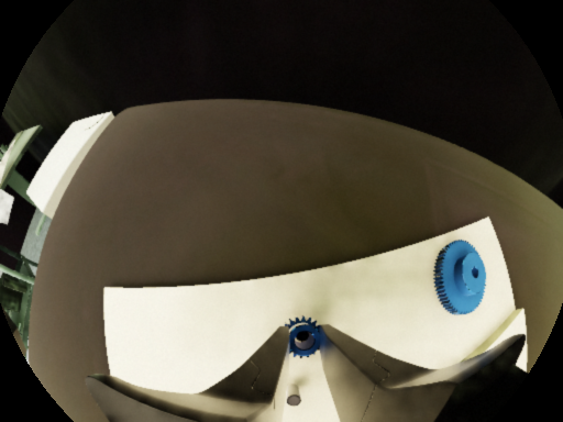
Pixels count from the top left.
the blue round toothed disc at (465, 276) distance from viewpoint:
99 mm.
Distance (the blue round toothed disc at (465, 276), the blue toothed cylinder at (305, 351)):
126 mm.
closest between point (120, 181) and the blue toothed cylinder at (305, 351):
The blue toothed cylinder at (305, 351).
